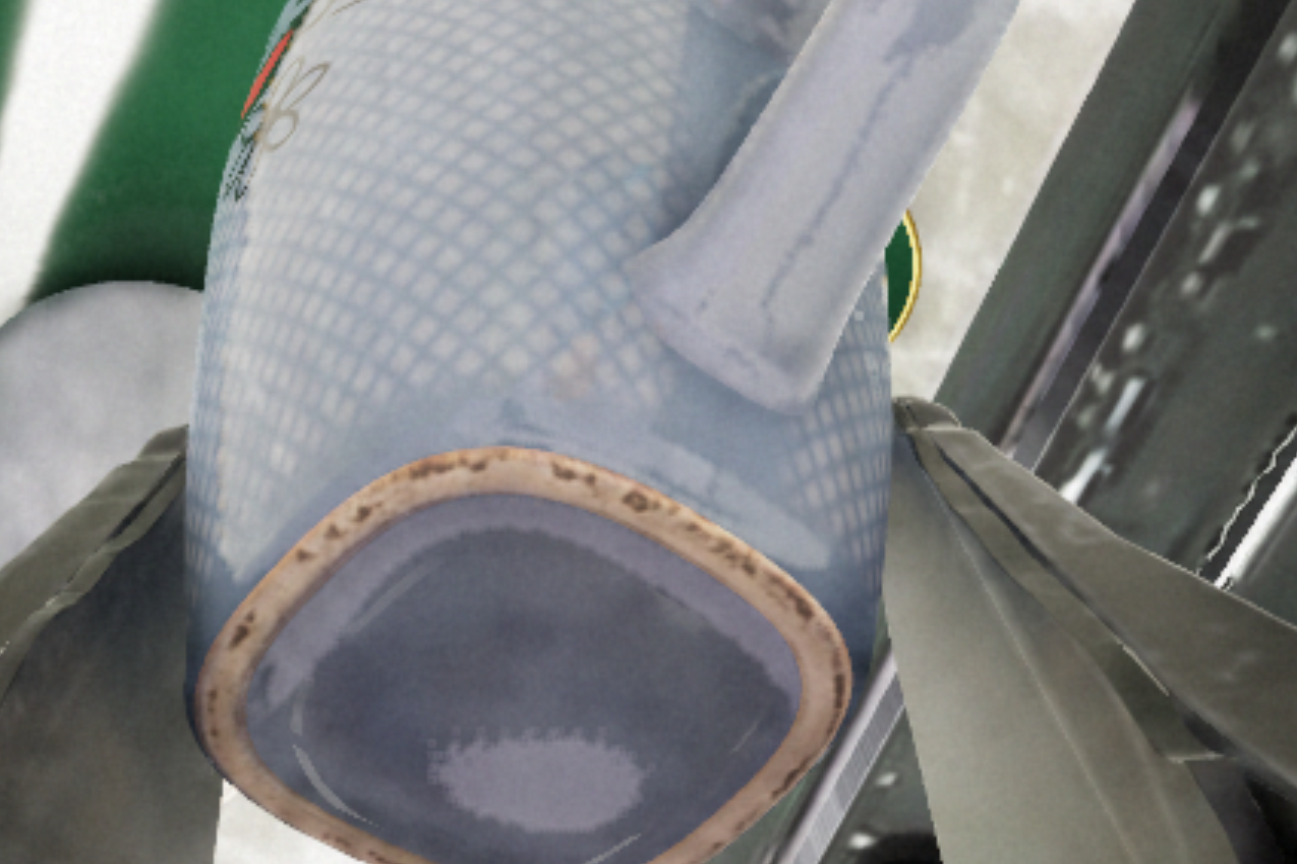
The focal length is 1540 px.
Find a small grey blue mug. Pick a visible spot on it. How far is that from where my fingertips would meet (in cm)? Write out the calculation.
Where the fingertips would meet: pixel (539, 379), depth: about 13.9 cm
Small grey blue mug: pixel (440, 215), depth: about 11.2 cm
Ahead = object depth - fingertip depth = 11.2 - 13.9 = -2.7 cm
Right of the fingertips: about -0.6 cm
Down from the fingertips: about -1.2 cm
Straight-line distance = sqrt(ahead^2 + right^2 + down^2) = sqrt((-2.7)^2 + (-0.6)^2 + (-1.2)^2) = 3.0 cm
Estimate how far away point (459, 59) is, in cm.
12.7
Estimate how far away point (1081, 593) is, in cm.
9.6
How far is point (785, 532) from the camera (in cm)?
10.3
